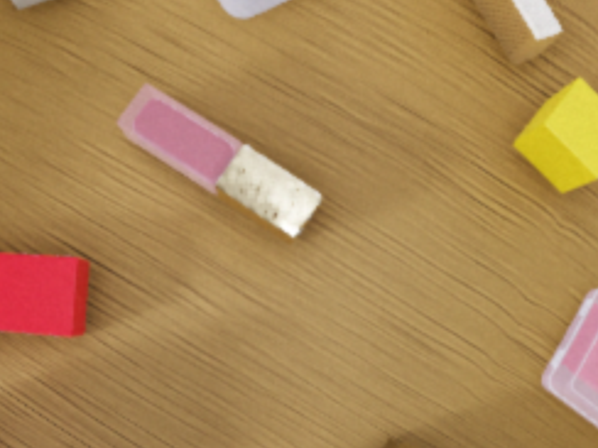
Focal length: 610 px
Q: How far is the pink lip gloss at (158, 121) from me, looking through this camera in cm? Number only.
A: 22.5
Q: What's the camera's distance to the surface at (491, 28) in cm? Number only.
A: 26.1
Q: So how far is the surface at (491, 28) from the surface at (501, 8) in cm? Number only.
A: 1.6
Q: What's the range from the camera to the surface at (25, 307) in cm? Number only.
A: 21.4
Q: Estimate how far from the lens the surface at (545, 35) is. (in cm) Number only.
A: 23.4
